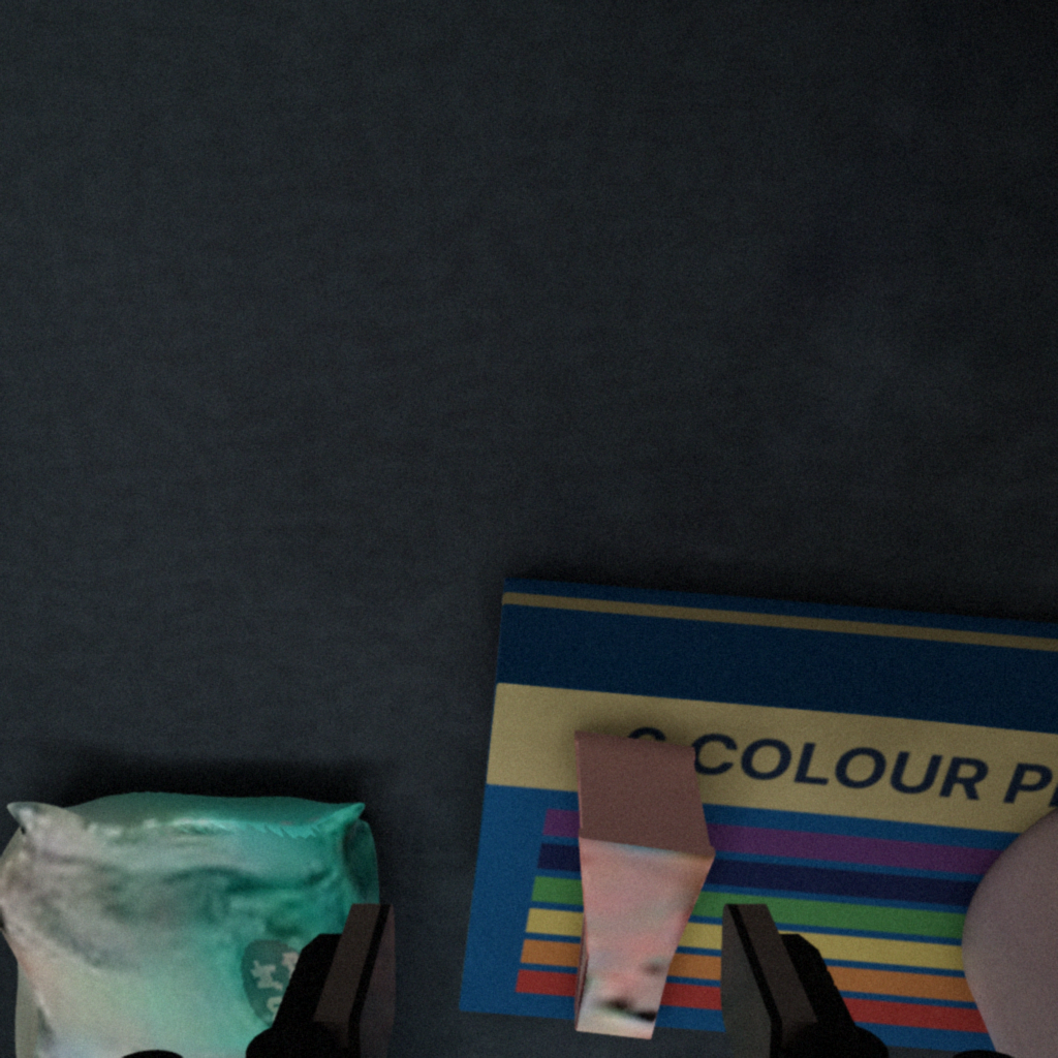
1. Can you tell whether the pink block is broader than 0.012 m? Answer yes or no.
yes
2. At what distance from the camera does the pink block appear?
0.217 m
